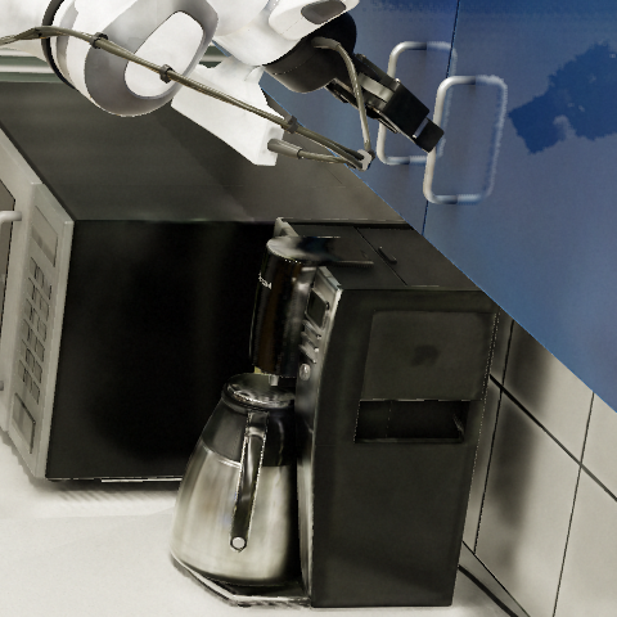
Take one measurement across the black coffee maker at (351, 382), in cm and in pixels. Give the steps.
Physical span ≈ 41.9 cm
Opposite edges: (314, 607), (378, 220)
Apparent span = √((378 − 314)² + (607 − 220)²) = 392 px
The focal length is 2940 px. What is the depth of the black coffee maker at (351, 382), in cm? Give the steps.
Distance from the camera = focal length × physical span ÷ apparent span = 2940 × 41.9 ÷ 392 = 314.2 cm
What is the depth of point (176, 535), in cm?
311.5
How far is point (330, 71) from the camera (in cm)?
226.0
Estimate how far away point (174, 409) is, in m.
3.275
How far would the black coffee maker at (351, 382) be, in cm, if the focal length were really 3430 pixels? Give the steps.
Distance from the camera = focal length × physical span ÷ apparent span = 3430 × 41.9 ÷ 392 = 366.6 cm
